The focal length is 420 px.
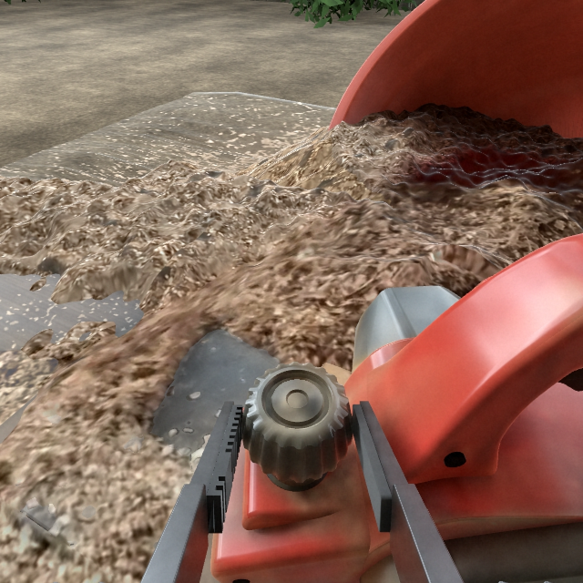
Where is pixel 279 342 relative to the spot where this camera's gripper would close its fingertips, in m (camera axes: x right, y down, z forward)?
(-0.012, -0.010, 0.167)

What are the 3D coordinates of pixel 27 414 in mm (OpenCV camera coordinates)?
(-179, 84, 285)

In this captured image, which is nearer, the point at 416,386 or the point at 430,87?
the point at 416,386

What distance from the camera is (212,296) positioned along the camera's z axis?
1.238ft

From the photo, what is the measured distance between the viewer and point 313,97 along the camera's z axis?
5.717 ft

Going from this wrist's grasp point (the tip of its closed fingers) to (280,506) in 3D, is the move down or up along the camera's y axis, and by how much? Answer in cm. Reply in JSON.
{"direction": "down", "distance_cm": 3.6}

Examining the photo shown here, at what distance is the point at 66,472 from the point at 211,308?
0.16 m

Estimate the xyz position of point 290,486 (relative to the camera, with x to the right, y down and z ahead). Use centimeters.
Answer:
(-0.1, 8.0, 17.2)

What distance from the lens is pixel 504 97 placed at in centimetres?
80.5

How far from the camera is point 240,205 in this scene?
483 millimetres

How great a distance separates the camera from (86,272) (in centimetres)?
38.7

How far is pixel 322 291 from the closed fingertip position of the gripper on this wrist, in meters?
0.21

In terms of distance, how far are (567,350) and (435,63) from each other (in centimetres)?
78.0

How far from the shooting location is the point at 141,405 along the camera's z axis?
0.28 meters

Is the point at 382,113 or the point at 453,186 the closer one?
the point at 453,186

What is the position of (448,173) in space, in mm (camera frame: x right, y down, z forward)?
(211, -159, 563)

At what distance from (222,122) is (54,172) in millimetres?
575

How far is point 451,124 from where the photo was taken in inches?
28.89

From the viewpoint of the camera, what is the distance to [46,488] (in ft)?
0.81

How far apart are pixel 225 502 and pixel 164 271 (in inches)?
11.62

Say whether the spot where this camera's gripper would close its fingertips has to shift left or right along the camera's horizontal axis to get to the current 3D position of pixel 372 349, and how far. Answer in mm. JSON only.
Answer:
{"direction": "right", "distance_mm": 37}

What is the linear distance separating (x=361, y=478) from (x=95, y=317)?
0.919 ft

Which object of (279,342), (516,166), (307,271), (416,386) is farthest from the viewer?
(516,166)

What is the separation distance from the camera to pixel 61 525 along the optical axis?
0.759 feet

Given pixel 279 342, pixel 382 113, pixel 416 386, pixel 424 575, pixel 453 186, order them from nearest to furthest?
pixel 424 575 < pixel 416 386 < pixel 279 342 < pixel 453 186 < pixel 382 113

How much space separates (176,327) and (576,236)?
0.958 feet
